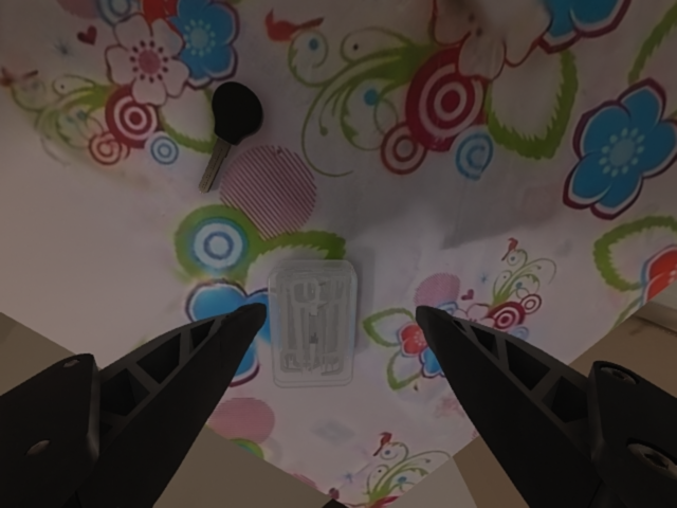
Question: How far does the black car key located at [237, 109] lie from the point of view of this shot?
(A) 6.2 centimeters
(B) 13.1 centimeters
Answer: B

Question: Now find how far the spot at pixel [564, 397] is from the black car key located at [237, 109].
(A) 38.5 centimeters
(B) 18.0 centimeters
Answer: B

Question: How far off is the spot at pixel [85, 395] from the spot at pixel [232, 112]?
(A) 13.8 centimeters
(B) 23.1 centimeters
Answer: A

Question: From the camera's point of view, which is nearer: the spot at pixel [523, 361] or the spot at pixel [88, 376]?
(A) the spot at pixel [88, 376]
(B) the spot at pixel [523, 361]
Answer: A

Question: How much distance separates the camera from the spot at pixel [85, 395]?
(A) 4.5 centimeters
(B) 1.6 centimeters
(C) 2.7 centimeters
Answer: A

Question: Straight-line distance, the spot at pixel [495, 381] to the spot at pixel [523, 361]?
Answer: 1.5 centimeters

